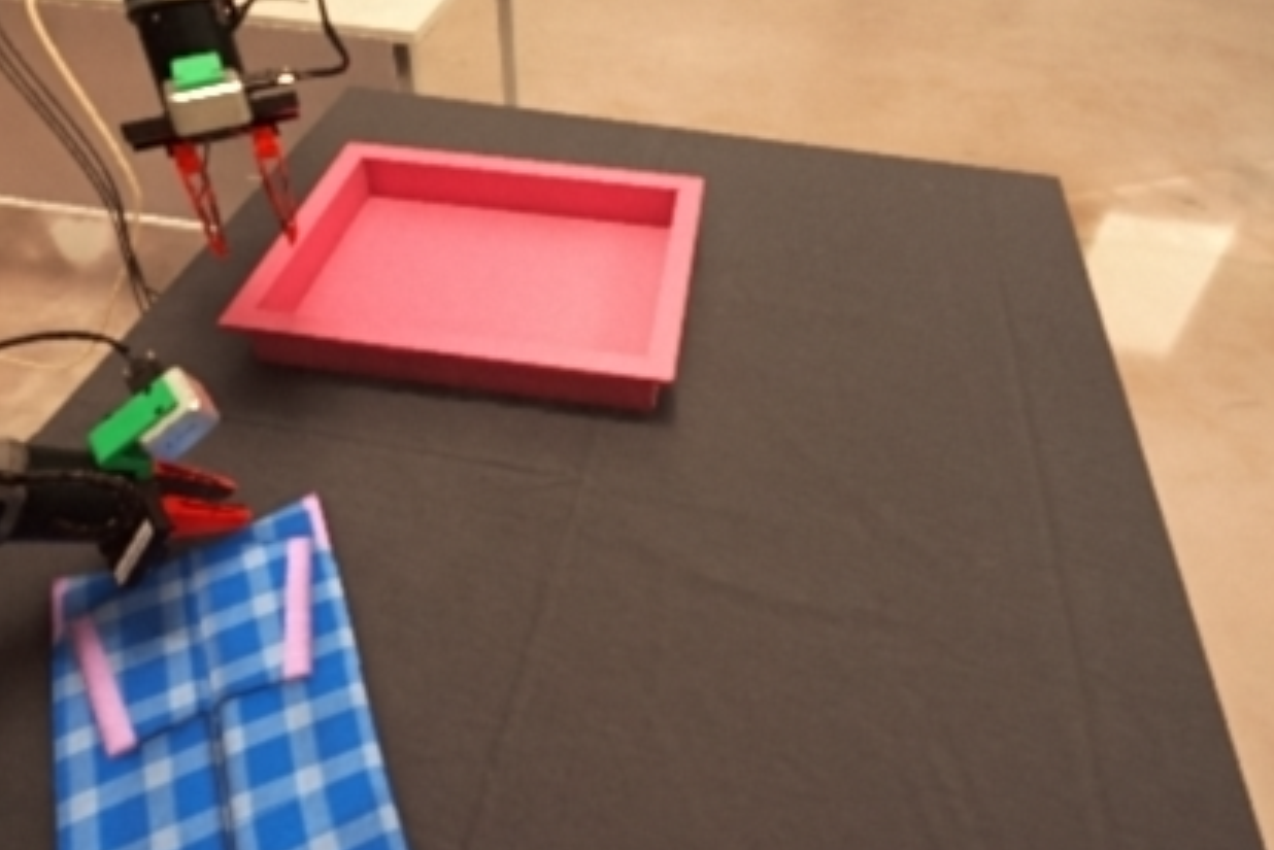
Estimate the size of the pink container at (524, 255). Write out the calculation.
Actual size ≈ 37.8 cm
Edges: (278, 244), (685, 296)
Size in pixels = √((685 - 278)² + (296 - 244)²) = 410 px
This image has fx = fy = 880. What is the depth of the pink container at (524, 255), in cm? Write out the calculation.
Depth = focal length · actual size / size in pixels = 880 · 37.8 / 410 = 81.1 cm
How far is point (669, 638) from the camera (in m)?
0.594
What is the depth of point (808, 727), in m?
0.551
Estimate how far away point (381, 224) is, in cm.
92.8
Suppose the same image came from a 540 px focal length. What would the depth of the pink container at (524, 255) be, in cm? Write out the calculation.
Depth = focal length · actual size / size in pixels = 540 · 37.8 / 410 = 49.8 cm
